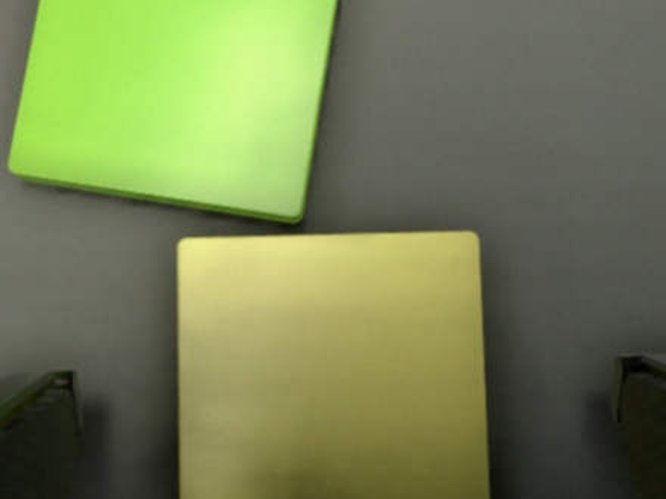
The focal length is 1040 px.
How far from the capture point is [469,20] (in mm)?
98

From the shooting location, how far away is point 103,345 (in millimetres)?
94

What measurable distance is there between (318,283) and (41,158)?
27 millimetres

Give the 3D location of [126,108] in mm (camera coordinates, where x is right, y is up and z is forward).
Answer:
(-18, 13, 93)

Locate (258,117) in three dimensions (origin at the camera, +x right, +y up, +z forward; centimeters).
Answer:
(-0.7, 1.2, 9.3)

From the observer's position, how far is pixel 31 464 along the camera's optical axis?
67 millimetres

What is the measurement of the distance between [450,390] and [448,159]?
2.1 centimetres

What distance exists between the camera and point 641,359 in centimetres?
8.2

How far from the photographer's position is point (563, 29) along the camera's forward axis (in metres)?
0.099

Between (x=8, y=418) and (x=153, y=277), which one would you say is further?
(x=153, y=277)

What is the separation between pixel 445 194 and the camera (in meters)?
0.096

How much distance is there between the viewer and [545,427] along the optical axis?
0.309 ft

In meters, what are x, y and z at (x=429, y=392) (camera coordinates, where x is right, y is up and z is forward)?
(0.008, -0.012, 0.090)

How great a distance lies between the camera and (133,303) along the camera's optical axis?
0.310 ft

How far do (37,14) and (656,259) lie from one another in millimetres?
62

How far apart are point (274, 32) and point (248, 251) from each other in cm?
2.0

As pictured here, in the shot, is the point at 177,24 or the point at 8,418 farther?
the point at 177,24

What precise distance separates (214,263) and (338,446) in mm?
19

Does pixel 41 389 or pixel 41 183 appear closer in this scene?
pixel 41 389

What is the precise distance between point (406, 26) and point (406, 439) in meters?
0.038

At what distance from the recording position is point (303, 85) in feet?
0.306
